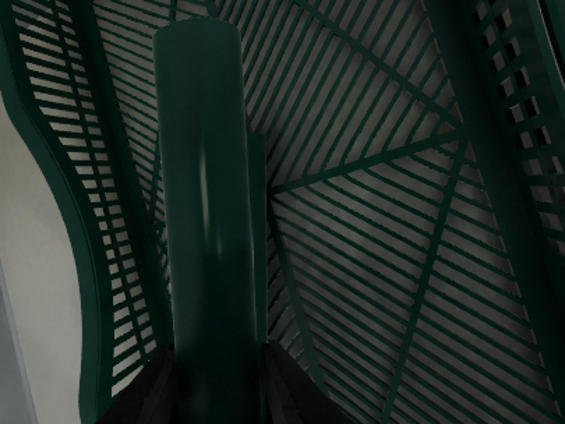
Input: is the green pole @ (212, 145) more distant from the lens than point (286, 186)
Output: No.
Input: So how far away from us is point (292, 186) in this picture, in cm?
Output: 16.9cm.
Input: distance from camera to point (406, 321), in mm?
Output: 163mm.
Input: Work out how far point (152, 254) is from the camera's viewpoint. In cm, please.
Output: 20.0cm.
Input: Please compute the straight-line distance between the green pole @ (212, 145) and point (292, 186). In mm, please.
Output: 108mm.
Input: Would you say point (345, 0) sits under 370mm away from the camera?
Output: Yes.
